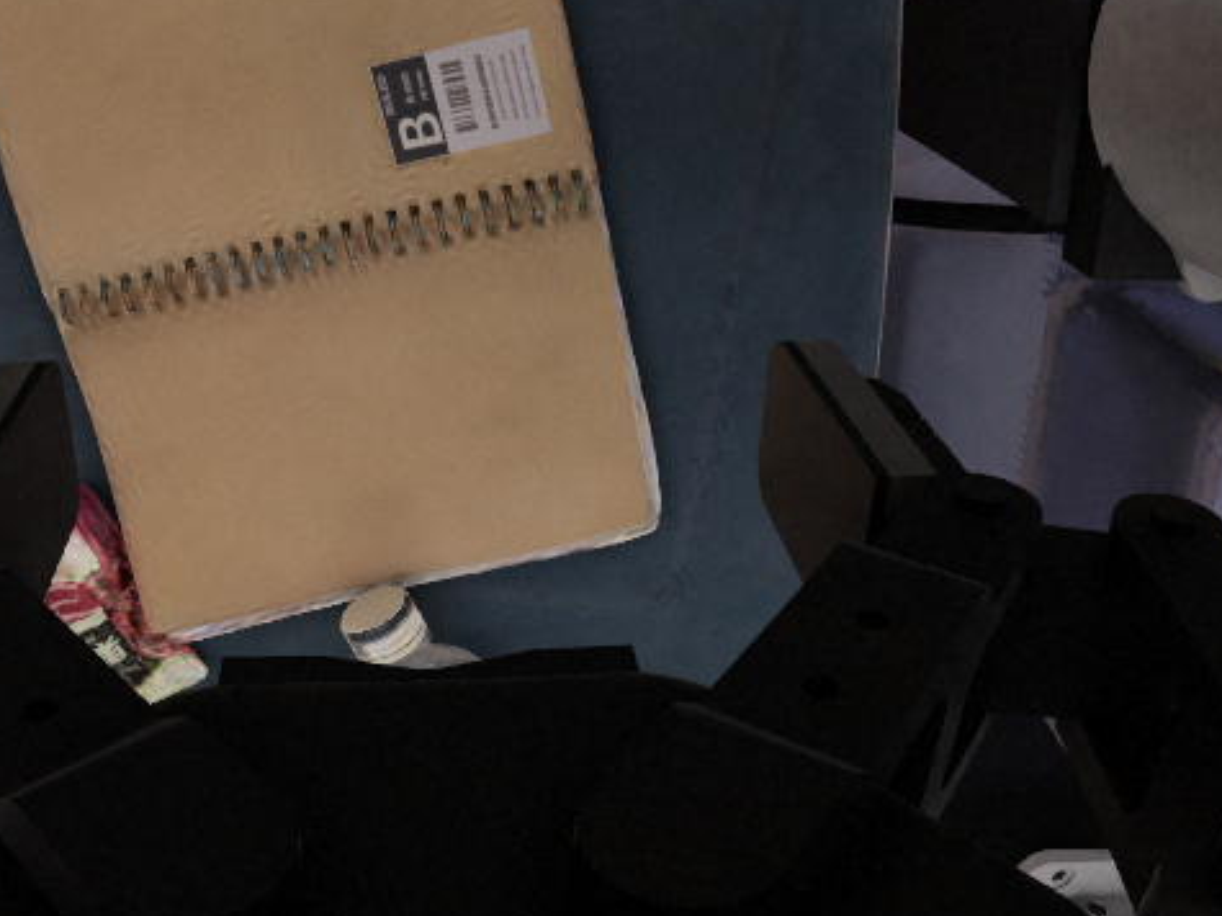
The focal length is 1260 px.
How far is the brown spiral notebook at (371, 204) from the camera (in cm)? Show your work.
Actual size ~ 21.1 cm
Endpoints: (41, 290), (591, 147)
Size in the image = sqrt((591 - 41)**2 + (290 - 147)**2) = 568 px
Depth = focal length * actual size / size in the image = 1260 * 21.1 / 568 = 46.8 cm
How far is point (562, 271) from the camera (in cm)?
45.8
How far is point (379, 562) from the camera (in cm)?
50.5
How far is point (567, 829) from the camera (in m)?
0.074
